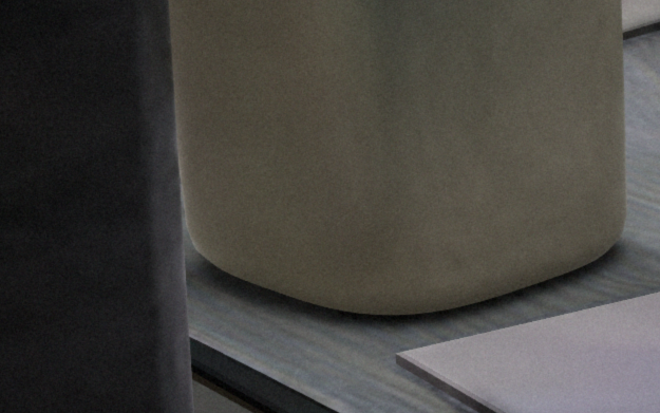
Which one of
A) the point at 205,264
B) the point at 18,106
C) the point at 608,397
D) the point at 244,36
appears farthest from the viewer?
the point at 205,264

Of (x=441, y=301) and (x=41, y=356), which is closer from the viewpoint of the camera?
(x=41, y=356)

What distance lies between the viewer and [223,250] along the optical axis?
86.7 centimetres

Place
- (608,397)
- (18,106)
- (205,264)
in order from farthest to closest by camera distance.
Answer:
(205,264), (608,397), (18,106)

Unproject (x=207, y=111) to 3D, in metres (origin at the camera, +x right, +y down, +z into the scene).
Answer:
(-0.032, -0.025, 0.854)

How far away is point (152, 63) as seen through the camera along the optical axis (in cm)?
59.1

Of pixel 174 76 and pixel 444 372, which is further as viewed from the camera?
pixel 174 76

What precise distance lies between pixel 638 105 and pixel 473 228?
197mm

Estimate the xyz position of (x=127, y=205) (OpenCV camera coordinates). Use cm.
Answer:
(-3.6, 0.0, 59.4)

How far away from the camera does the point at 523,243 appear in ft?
2.77

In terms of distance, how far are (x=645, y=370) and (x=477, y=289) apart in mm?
65

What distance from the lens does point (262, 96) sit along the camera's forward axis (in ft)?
2.73

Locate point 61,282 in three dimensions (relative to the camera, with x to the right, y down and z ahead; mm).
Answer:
(-48, 14, 590)

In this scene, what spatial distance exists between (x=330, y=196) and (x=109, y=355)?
0.767 feet

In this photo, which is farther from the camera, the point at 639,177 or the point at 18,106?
the point at 639,177

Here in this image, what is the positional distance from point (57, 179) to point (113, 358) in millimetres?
37

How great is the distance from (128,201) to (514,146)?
0.26 metres

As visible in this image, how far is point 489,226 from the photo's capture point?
83.5cm

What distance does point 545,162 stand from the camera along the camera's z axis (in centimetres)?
84.3

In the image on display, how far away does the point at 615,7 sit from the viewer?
854 millimetres

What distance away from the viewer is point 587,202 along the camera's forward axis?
857mm

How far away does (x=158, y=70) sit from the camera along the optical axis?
0.59 meters
